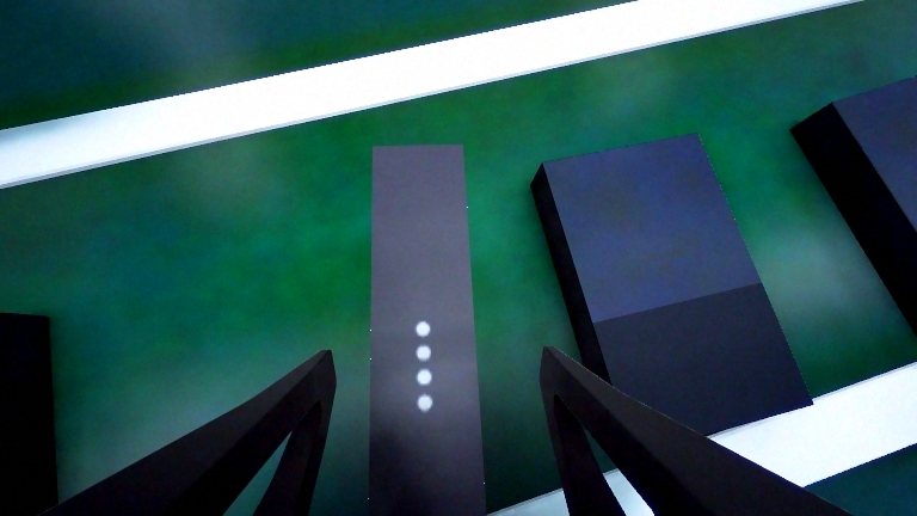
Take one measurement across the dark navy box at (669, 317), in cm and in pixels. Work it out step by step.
Actual span ≈ 17.0 cm
Endpoints: (599, 151), (718, 431)
Span in the image = √((718 - 599)² + (431 - 151)²) = 304 px
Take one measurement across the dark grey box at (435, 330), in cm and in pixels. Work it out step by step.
Actual span ≈ 3.5 cm
Endpoints: (370, 330), (474, 330)
Span in the image = 474 - 370 = 104 px
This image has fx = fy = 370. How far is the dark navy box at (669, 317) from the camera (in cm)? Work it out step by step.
Distance from the camera = focal length · actual span / span in the image = 370 · 17.0 / 304 = 20.7 cm
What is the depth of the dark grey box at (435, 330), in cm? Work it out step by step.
Distance from the camera = focal length · actual span / span in the image = 370 · 3.5 / 104 = 12.5 cm
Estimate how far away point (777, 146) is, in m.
0.280
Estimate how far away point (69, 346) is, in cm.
22.3
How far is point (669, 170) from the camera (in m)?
0.234
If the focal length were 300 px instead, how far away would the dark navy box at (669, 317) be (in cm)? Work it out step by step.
Distance from the camera = focal length · actual span / span in the image = 300 · 17.0 / 304 = 16.8 cm
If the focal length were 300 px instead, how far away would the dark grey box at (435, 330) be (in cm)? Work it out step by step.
Distance from the camera = focal length · actual span / span in the image = 300 · 3.5 / 104 = 10.1 cm
